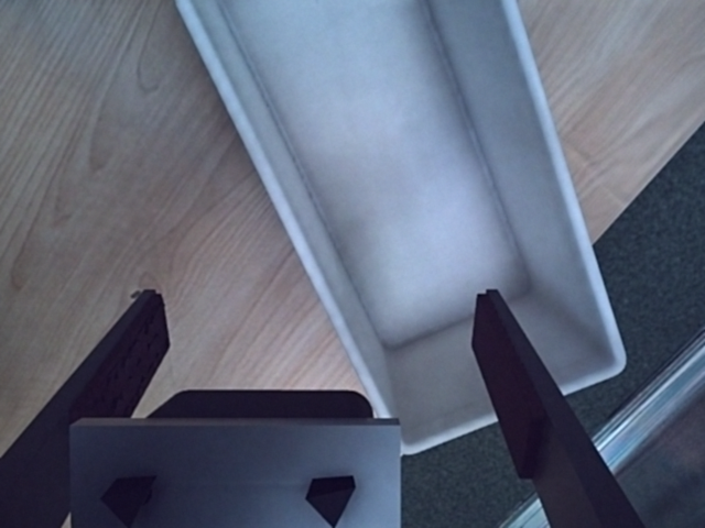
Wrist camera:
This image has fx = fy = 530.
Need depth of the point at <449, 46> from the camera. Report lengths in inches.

That's 10.0in.

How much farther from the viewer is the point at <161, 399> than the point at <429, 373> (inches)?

Around 2.0in deeper.

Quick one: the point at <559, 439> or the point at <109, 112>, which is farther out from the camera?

It's the point at <109, 112>.

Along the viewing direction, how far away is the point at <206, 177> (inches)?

11.2in or so.

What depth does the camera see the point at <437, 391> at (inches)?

It's about 9.9in away.

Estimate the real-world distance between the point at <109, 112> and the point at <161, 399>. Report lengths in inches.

Just about 6.6in.

